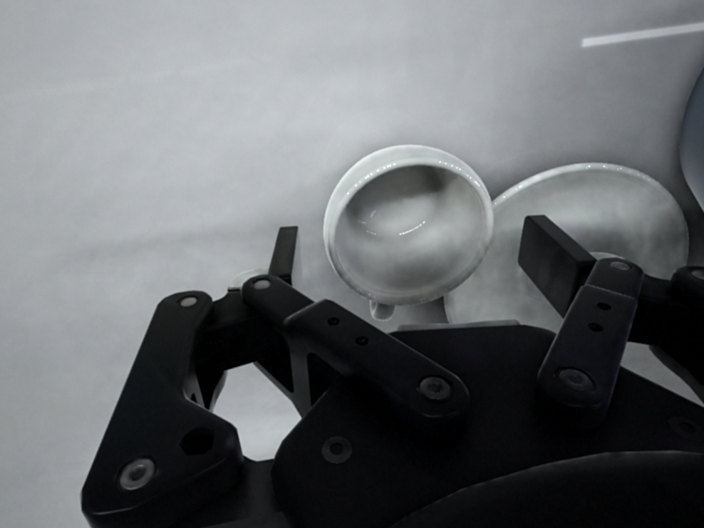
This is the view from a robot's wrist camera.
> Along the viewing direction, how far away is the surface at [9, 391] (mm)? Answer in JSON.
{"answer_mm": 247}
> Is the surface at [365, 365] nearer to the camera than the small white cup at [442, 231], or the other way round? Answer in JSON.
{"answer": "surface at [365, 365]"}
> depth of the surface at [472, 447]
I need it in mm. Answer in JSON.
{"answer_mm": 74}
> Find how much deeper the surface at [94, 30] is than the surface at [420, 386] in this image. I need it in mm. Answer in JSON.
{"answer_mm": 81}
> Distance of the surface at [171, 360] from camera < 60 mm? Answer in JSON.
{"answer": false}
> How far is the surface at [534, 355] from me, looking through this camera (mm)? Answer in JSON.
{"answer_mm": 93}
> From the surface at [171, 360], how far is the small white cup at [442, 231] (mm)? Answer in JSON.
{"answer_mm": 132}
